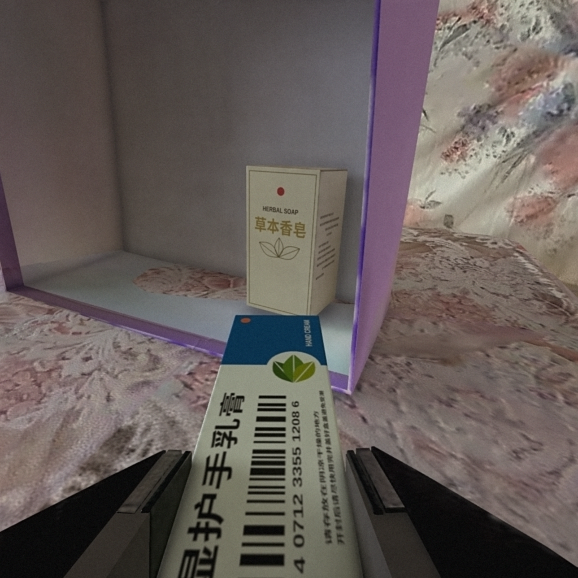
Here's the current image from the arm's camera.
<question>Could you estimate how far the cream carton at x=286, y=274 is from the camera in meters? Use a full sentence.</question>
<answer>The z-distance from the camera to the cream carton at x=286, y=274 is 0.226 meters.</answer>
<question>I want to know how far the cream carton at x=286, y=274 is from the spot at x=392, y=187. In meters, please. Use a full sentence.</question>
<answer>The 3D distance between the cream carton at x=286, y=274 and the spot at x=392, y=187 comes to 0.085 meters.</answer>
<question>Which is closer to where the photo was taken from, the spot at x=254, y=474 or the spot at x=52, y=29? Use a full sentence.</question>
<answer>Looking at the spot at x=254, y=474 and the spot at x=52, y=29, the camera sits closer to the spot at x=254, y=474.</answer>
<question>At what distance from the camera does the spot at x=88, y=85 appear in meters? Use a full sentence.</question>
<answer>Relative to the camera, the spot at x=88, y=85 sits at a depth of 0.313 meters.</answer>
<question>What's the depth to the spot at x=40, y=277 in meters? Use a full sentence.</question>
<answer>The camera depth at the spot at x=40, y=277 is 0.306 meters.</answer>
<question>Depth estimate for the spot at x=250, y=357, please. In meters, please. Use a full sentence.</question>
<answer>The distance from the camera to the spot at x=250, y=357 is 0.103 meters.</answer>
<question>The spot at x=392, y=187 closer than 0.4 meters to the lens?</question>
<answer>yes</answer>
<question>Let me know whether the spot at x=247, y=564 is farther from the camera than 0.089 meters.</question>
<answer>no</answer>
